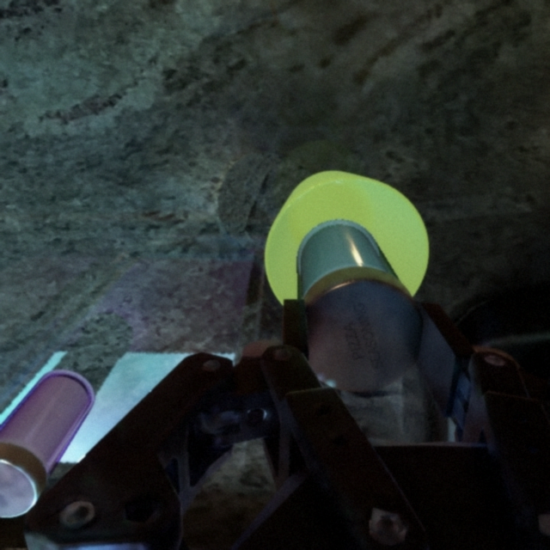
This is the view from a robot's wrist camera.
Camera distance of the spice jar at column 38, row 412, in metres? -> It's roughly 0.294 metres from the lens.
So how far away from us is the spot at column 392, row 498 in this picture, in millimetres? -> Around 74 millimetres.
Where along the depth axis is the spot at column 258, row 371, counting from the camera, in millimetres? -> It's about 125 millimetres away.
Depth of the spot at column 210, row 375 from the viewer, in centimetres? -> That's 11.2 centimetres.
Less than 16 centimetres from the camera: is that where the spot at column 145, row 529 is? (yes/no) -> Yes.
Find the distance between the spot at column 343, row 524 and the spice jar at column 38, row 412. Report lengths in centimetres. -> 27.9 centimetres or so.
